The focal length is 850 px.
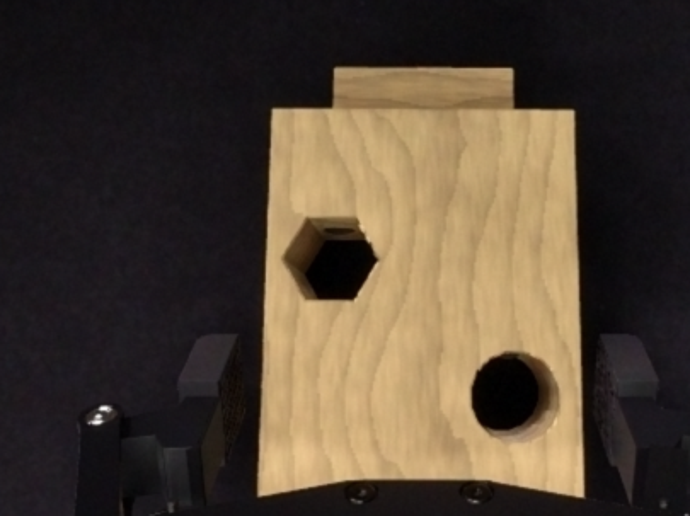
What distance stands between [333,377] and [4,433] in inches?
3.17

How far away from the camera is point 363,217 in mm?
160

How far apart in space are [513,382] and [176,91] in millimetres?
101

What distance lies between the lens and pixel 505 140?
159 millimetres

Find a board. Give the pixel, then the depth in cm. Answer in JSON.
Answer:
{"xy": [411, 186], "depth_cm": 16.0}

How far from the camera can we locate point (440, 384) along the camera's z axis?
155 mm

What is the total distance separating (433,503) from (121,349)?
0.318 ft

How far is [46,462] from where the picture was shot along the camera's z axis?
7.52 inches

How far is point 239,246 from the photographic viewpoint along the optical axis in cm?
19.3

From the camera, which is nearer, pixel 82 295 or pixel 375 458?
pixel 375 458

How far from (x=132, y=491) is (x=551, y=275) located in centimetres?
8.3

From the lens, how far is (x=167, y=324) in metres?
0.192

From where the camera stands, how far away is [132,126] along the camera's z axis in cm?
19.8

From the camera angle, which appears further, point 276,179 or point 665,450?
point 276,179

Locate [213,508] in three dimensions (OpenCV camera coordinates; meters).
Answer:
(-0.017, 0.034, 0.120)

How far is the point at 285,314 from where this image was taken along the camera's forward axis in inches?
6.27

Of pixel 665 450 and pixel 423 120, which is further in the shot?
pixel 423 120

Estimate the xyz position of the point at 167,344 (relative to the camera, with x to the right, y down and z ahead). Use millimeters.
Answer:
(-38, 19, 192)
